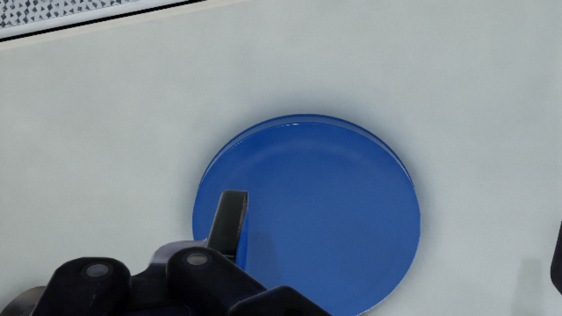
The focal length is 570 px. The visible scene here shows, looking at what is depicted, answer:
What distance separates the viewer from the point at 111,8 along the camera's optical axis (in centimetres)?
34.5

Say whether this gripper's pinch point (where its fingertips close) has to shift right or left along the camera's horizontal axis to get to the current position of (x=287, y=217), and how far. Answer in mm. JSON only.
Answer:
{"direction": "left", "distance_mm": 32}

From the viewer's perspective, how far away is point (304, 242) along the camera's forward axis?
19.4 cm

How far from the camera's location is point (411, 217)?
0.189 m

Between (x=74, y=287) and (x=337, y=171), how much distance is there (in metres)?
0.101

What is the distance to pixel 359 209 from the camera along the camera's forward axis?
0.189 m

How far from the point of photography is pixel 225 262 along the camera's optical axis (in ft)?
0.366

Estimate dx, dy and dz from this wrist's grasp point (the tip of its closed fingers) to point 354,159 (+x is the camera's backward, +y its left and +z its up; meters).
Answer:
(-0.012, 0.011, 0.016)

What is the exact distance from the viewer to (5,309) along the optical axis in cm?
21.2

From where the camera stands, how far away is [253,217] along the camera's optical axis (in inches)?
7.53

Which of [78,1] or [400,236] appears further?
[78,1]

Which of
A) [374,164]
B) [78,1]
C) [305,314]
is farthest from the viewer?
[78,1]

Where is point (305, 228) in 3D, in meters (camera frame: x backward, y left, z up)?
(-0.192, -0.008, -0.024)

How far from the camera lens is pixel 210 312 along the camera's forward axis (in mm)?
100

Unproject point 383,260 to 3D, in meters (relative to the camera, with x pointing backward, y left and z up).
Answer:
(-0.195, -0.035, -0.035)

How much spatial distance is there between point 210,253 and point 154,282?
1.3cm

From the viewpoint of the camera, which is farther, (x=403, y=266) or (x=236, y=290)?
(x=403, y=266)

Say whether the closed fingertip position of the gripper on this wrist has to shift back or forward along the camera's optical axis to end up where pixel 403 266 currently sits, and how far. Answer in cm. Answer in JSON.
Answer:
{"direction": "forward", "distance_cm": 2.5}

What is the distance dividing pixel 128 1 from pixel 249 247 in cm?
21.4

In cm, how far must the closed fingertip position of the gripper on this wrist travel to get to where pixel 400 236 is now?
2.4

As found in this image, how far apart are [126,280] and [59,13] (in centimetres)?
28.6

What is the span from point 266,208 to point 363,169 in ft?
0.115

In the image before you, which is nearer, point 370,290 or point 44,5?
point 370,290

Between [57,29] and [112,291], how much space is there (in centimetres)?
29.6

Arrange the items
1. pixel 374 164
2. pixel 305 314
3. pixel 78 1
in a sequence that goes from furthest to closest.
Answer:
pixel 78 1 > pixel 374 164 > pixel 305 314

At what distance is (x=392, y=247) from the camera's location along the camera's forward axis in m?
0.193

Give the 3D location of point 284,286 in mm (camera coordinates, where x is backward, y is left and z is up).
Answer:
(-98, -1, -22)
